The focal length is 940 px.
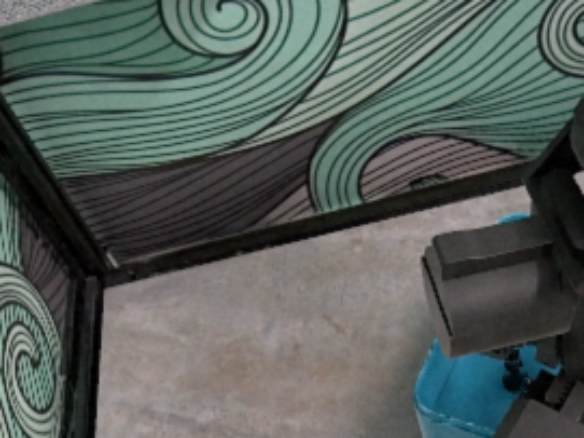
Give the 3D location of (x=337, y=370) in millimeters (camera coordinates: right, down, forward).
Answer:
(35, 117, 717)

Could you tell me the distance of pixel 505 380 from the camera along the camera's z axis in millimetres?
656

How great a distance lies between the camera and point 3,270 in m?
0.777

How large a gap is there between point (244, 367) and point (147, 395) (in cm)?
8.2

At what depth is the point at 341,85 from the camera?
80.8 centimetres

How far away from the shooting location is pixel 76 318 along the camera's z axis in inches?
35.15

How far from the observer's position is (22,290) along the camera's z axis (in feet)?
2.627

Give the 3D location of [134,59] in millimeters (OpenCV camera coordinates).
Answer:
(-124, -125, 772)

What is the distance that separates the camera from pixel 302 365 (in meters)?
0.728

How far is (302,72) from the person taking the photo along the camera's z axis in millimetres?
795

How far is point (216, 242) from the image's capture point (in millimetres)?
919

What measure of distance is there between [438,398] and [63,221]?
0.373 metres

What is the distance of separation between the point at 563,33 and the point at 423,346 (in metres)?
0.291

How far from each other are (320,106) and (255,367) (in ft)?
0.768

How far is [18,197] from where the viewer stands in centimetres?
84.4

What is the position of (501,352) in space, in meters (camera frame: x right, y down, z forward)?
(0.118, 0.075, 0.519)

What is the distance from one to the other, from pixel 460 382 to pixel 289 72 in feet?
0.965
